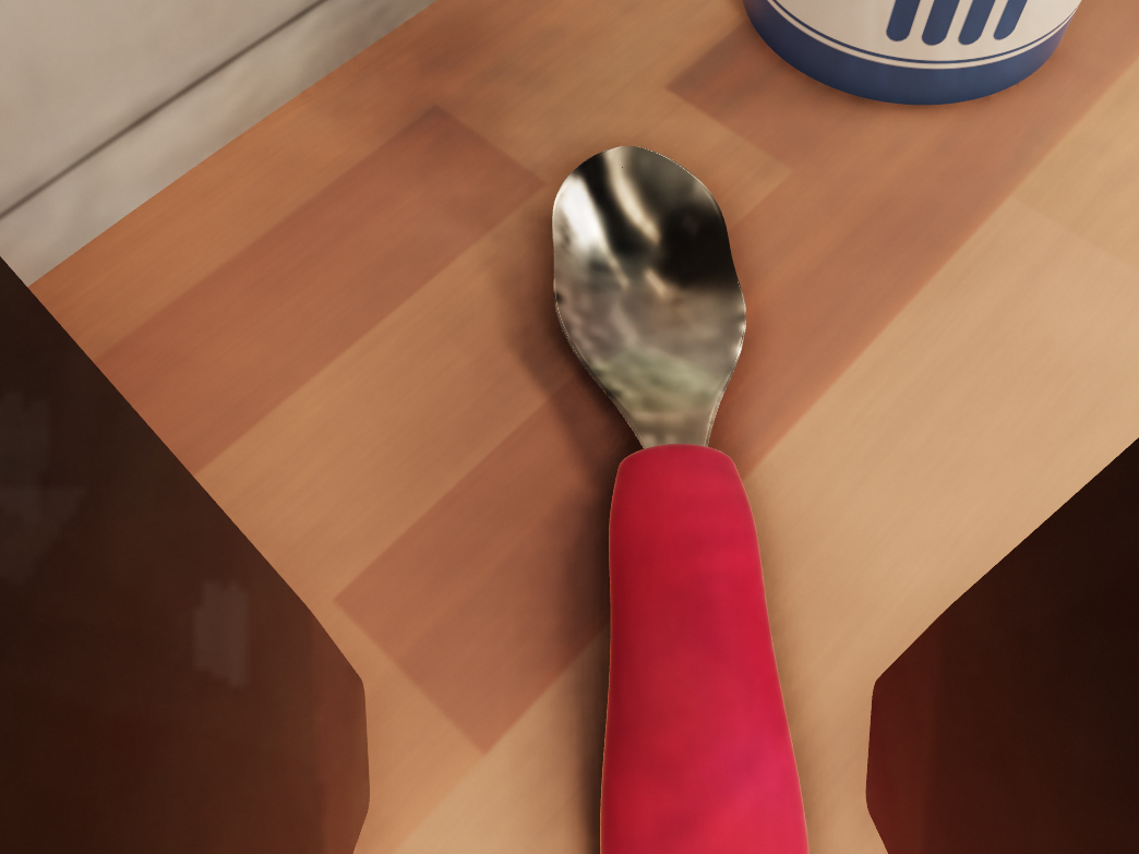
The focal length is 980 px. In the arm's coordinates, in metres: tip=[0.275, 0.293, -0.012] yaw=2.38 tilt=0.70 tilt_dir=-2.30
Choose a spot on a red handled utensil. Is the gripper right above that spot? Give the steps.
Red handled utensil: at (673, 600)
Going straight down, the gripper lands at: (616, 786)
Gap right in the picture ≈ 0.008 m
Gap up in the picture ≈ 0.021 m
Picture right, in the arm's axes = (cos(yaw), sin(yaw)) = (cos(2.38), sin(2.38)) = (-0.724, 0.690)
Picture up, in the arm's axes = (-sin(yaw), cos(yaw)) = (-0.690, -0.724)
Move = gap right × picture right + gap up × picture up = 0.008 × (-0.724, 0.690) + 0.021 × (-0.690, -0.724) = (-0.020, -0.010) m
Goal = tip + move = (0.275, 0.293) + (-0.020, -0.010) = (0.255, 0.283) m
Distance to move = √((-0.020)² + (-0.010)²) = 0.022 m
Lined up (within 0.02 m)? 0.022 ≥ 0.02, so no
